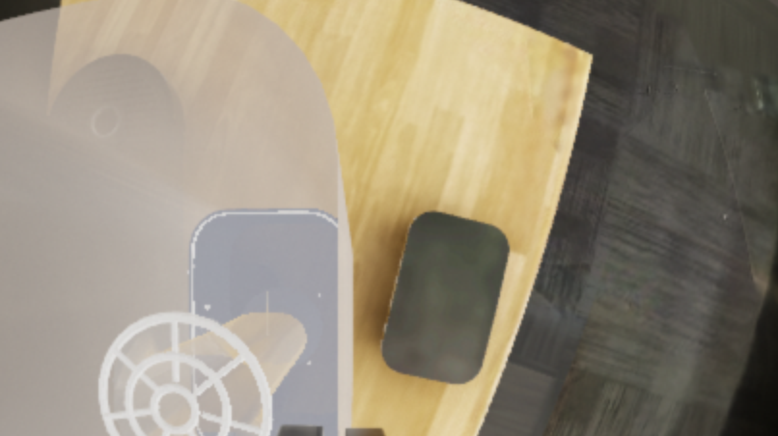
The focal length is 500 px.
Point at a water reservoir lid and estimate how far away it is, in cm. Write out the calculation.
Position in the image: (423, 342)
Edge pixels: (426, 377), (464, 218)
Apparent size = √((464 − 426)² + (377 − 218)²) = 163 px
Physical size ≈ 11.8 cm
Depth = focal length × physical size ÷ apparent size = 500 × 11.8 ÷ 163 = 36.2 cm
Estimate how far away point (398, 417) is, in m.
0.373
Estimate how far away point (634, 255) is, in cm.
109.2
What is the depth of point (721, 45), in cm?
110.7
